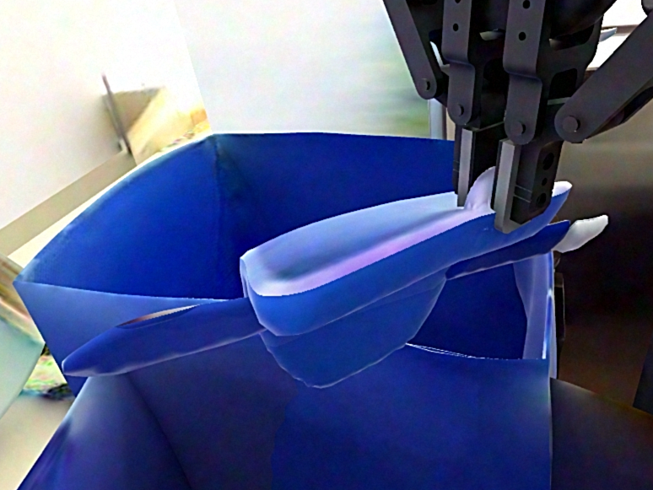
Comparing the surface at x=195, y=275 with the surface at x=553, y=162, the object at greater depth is the surface at x=195, y=275.
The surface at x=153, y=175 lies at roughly 86.0 centimeters from the camera.
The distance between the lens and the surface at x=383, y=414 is 53.4 centimeters.
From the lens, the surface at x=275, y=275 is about 17.4 centimeters away.
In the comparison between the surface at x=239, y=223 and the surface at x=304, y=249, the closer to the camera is the surface at x=304, y=249.
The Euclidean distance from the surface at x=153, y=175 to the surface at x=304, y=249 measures 74.7 centimeters.
